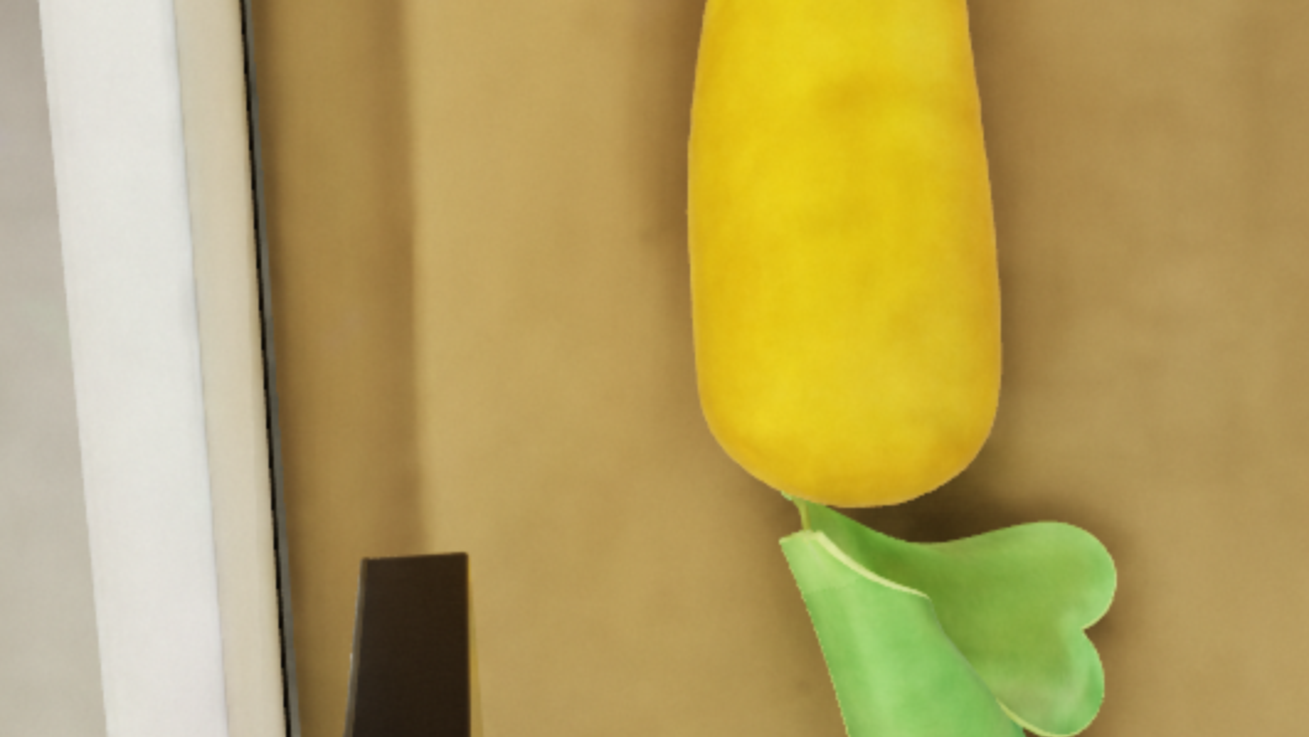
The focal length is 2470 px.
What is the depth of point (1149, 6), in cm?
31.0
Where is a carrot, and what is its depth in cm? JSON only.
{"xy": [913, 639], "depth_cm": 28.7}
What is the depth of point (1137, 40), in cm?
31.1
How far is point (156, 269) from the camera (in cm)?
23.1
